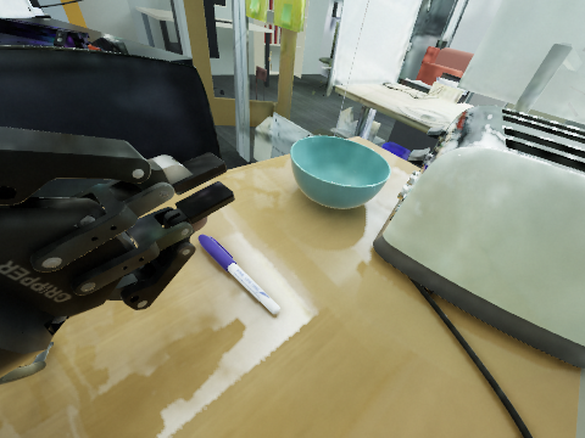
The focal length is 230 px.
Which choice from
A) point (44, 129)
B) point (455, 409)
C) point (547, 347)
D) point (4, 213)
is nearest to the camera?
point (4, 213)

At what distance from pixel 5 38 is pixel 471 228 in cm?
87.9

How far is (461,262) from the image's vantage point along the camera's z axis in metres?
0.24

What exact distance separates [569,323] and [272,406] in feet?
0.99

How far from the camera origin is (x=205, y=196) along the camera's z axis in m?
0.19

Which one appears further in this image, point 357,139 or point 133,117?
point 357,139

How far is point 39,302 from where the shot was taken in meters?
0.13

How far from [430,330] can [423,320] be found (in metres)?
0.01

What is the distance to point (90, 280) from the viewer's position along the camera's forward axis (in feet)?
0.46

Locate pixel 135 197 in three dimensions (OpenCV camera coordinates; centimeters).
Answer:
(-8.5, -1.2, 13.8)

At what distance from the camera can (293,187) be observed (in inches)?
16.79

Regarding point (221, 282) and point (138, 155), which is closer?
point (138, 155)

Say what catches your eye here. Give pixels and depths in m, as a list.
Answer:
- teal bowl (335, 179): 0.454 m
- black power cord (523, 428): 0.182 m

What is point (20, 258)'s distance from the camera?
118mm

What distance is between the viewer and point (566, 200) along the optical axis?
173mm

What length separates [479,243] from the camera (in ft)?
0.73

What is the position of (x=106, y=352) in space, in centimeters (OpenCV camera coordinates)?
(-15.7, 11.6, 21.8)

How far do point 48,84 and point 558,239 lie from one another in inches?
25.67
